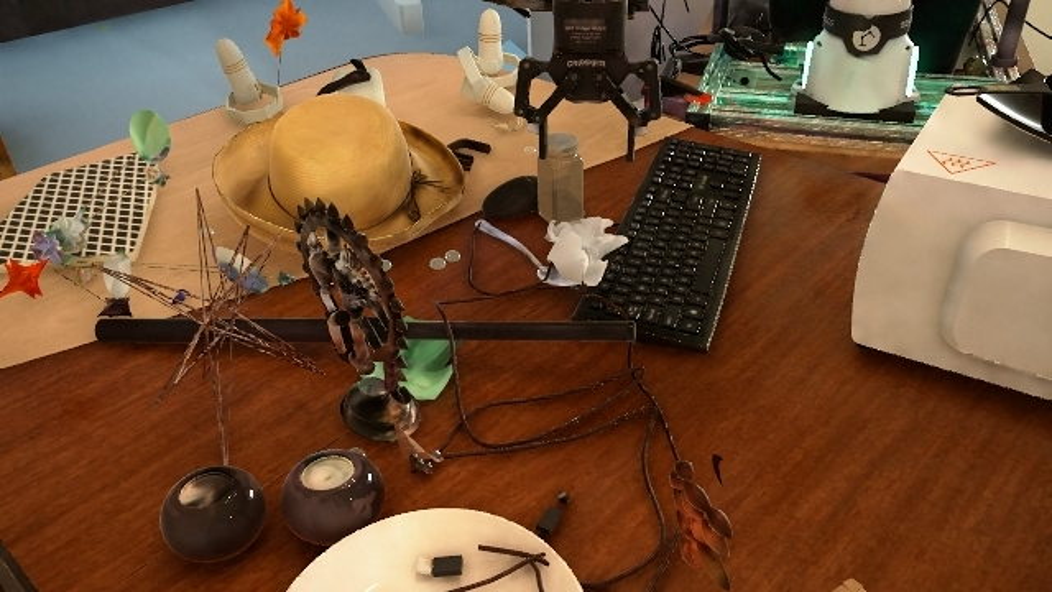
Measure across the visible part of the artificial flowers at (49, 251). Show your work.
Actual size ≈ 4.6 cm
Edges: (33, 236), (65, 267)
Size in pixels = √((65 - 33)² + (267 - 236)²) = 45 px
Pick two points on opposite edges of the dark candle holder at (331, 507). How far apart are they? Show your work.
Actual size ≈ 7.7 cm
Edges: (284, 520), (377, 469)
Size in pixels = √((377 - 284)² + (520 - 469)²) = 106 px
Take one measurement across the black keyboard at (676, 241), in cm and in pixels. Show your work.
Actual size ≈ 13.7 cm
Edges: (619, 226), (734, 258)
Size in pixels = √((734 - 619)² + (258 - 226)²) = 119 px
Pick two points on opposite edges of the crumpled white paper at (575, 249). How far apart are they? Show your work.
Actual size ≈ 7.1 cm
Edges: (560, 272), (598, 217)
Size in pixels = √((598 - 560)² + (272 - 217)²) = 67 px
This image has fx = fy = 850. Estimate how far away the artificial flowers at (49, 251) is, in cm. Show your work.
Distance = focal length · actual size / size in pixels = 850 · 4.6 / 45 = 86.9 cm
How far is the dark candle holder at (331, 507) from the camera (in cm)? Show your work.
Distance = focal length · actual size / size in pixels = 850 · 7.7 / 106 = 61.7 cm
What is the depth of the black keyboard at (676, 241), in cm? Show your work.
Distance = focal length · actual size / size in pixels = 850 · 13.7 / 119 = 97.9 cm
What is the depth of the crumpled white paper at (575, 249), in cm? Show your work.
Distance = focal length · actual size / size in pixels = 850 · 7.1 / 67 = 90.1 cm
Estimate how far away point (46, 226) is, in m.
1.079
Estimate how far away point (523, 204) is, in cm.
107.5
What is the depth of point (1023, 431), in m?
0.734
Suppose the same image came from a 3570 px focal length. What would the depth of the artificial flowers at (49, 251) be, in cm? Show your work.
Distance = focal length · actual size / size in pixels = 3570 · 4.6 / 45 = 364.9 cm
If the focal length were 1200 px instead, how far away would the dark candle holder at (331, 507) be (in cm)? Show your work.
Distance = focal length · actual size / size in pixels = 1200 · 7.7 / 106 = 87.2 cm
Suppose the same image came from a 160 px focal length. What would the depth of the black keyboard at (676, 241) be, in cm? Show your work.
Distance = focal length · actual size / size in pixels = 160 · 13.7 / 119 = 18.4 cm
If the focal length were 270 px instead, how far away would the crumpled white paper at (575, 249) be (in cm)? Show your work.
Distance = focal length · actual size / size in pixels = 270 · 7.1 / 67 = 28.6 cm
